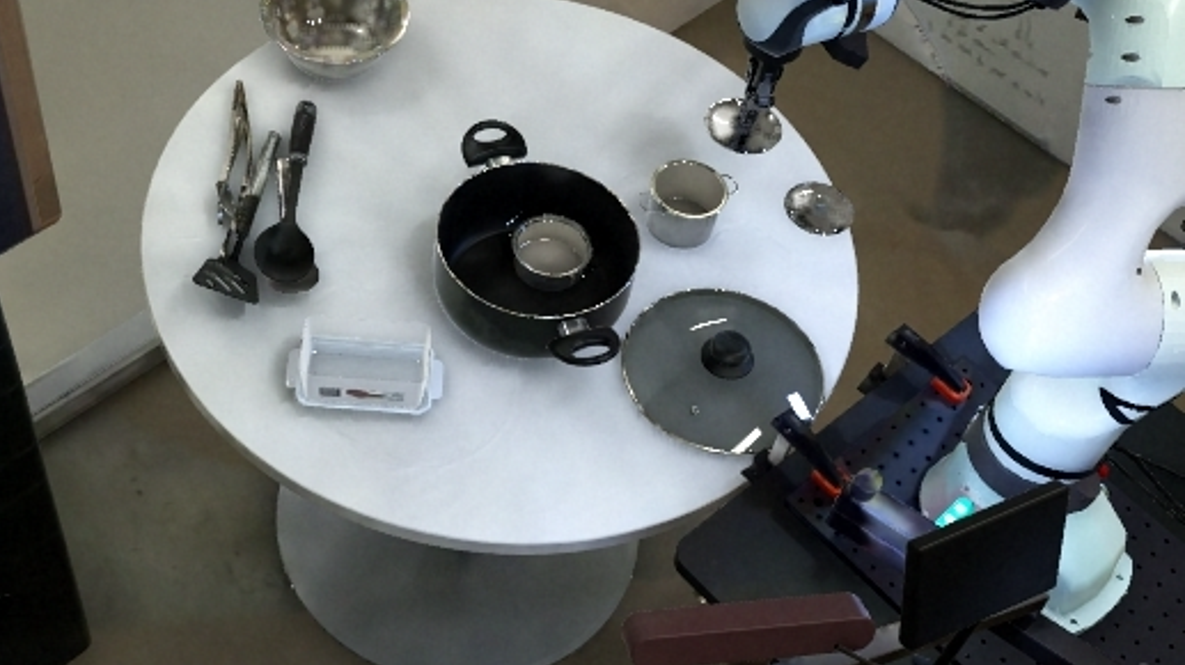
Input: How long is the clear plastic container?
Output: 0.15 m
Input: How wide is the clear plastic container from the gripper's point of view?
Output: 0.10 m
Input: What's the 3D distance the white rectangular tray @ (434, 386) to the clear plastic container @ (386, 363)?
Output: 0.07 m
